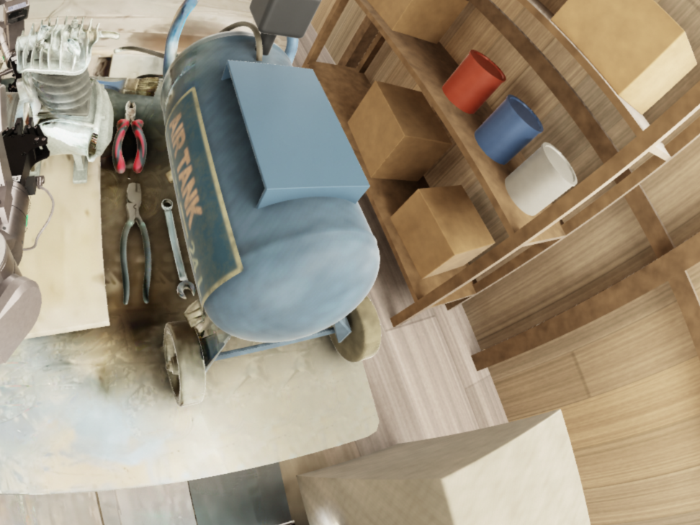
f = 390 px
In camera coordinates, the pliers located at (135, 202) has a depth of 58 cm.
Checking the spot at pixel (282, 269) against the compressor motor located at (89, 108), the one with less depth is the spot at pixel (282, 269).
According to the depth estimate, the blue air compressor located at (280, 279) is 36 cm from the camera.
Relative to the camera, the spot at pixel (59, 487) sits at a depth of 35 cm.
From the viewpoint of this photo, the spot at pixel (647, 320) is 111 cm away.
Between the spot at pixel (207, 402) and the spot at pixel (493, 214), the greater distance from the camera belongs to the spot at pixel (493, 214).
